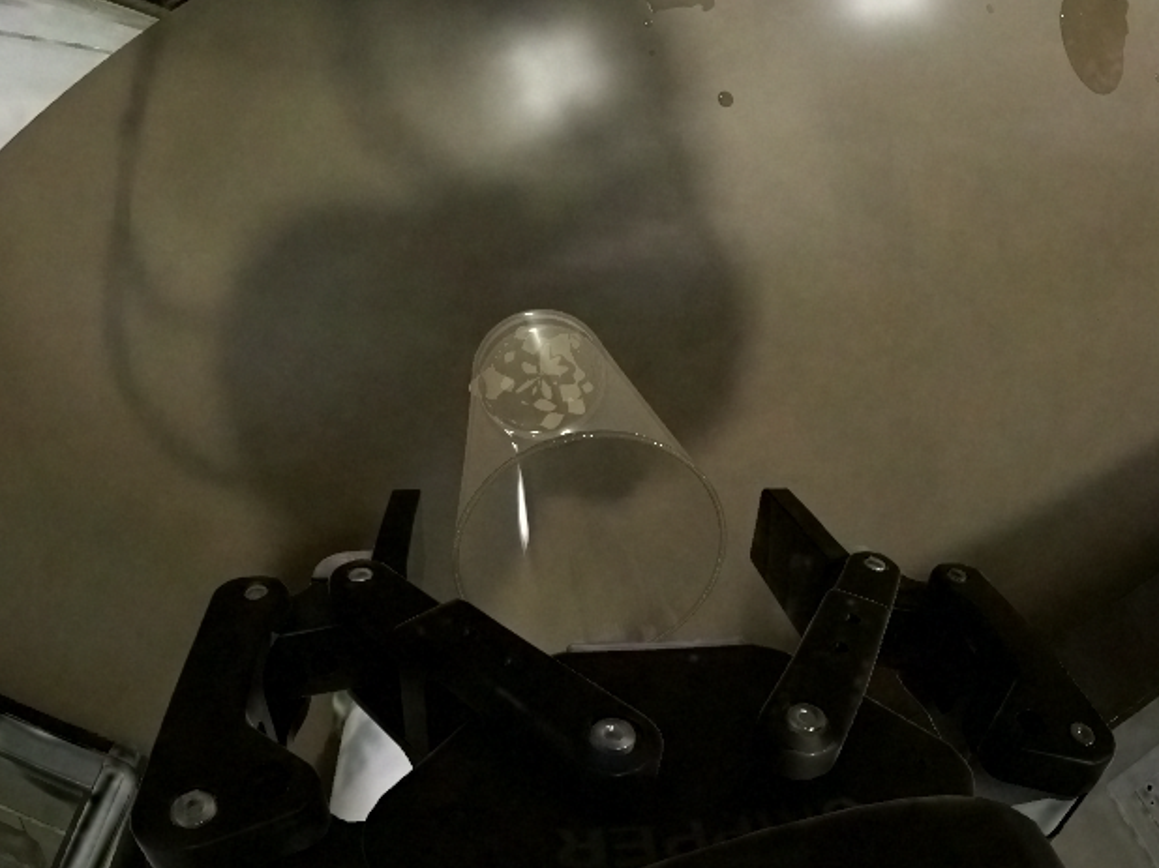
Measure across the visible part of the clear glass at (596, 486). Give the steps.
Real size ≈ 6.8 cm
Edge pixels: (463, 472), (720, 500)
Size in pixels = √((720 − 463)² + (500 − 472)²) = 259 px
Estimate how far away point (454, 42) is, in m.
0.227
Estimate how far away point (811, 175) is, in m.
0.254
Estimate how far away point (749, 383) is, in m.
0.307
